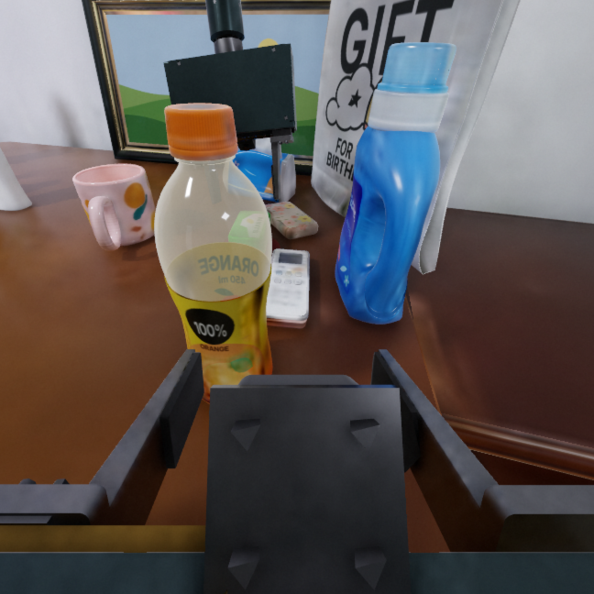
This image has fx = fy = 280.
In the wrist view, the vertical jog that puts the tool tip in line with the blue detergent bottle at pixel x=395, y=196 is 8.1 cm up.
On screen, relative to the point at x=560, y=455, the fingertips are higher.
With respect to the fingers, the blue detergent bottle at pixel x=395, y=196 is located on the right.
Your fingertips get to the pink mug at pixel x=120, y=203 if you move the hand 22.3 cm left, 7.0 cm up and 28.7 cm forward.
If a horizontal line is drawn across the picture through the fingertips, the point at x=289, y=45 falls above it.
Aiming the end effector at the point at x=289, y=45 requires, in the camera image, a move up.
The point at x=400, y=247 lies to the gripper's right.
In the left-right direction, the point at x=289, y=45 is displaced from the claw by 0.8 cm right.
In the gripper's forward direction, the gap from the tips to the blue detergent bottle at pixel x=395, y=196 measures 12.2 cm.
